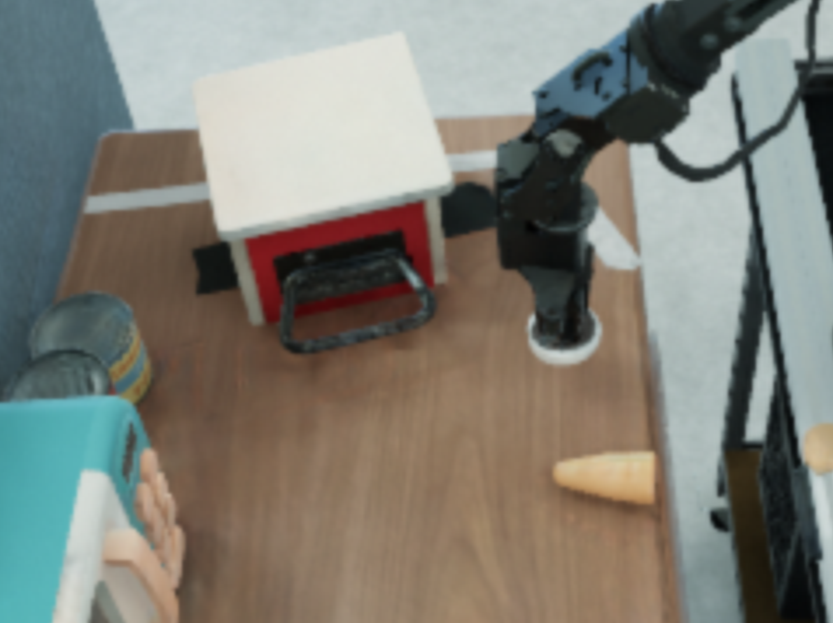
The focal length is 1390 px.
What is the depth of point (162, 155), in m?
1.046
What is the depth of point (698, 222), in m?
1.849
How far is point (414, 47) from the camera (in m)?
2.130
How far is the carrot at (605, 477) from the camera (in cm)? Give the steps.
Physical size: about 6.0 cm
Edge pixels: (553, 477), (654, 477)
Size in the image = 654 - 553 = 101 px
Distance = focal length * physical size / size in the image = 1390 * 6.0 / 101 = 82.6 cm
